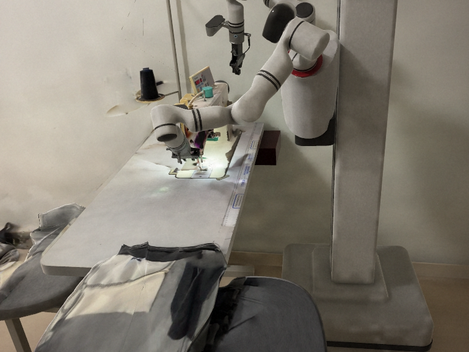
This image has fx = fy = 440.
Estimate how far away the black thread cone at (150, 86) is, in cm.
183.1
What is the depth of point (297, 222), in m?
2.21
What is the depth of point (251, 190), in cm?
218.1
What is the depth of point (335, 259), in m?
1.62
